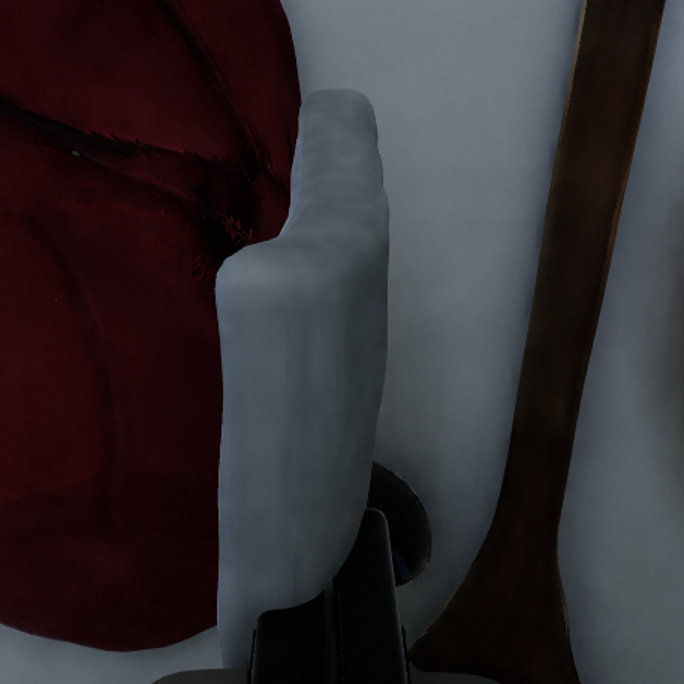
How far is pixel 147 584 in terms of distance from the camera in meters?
0.271

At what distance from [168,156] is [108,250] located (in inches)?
1.10

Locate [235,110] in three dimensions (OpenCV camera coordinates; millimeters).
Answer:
(-23, -49, 225)

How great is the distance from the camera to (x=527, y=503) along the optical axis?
23.7 centimetres

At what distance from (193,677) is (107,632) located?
0.674 ft

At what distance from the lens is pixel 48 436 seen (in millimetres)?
255

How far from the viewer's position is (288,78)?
231mm

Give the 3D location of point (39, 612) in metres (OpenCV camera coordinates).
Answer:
(-0.090, 0.080, 0.283)

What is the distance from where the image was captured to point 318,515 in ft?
0.316

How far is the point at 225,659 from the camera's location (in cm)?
10.4

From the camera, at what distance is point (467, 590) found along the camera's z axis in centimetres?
25.3

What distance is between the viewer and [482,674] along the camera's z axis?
10.36 inches

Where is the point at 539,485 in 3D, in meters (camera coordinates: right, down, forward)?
(0.047, 0.035, 0.235)

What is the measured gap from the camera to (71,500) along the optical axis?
25.9cm

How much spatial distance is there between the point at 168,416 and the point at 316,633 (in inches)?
6.02
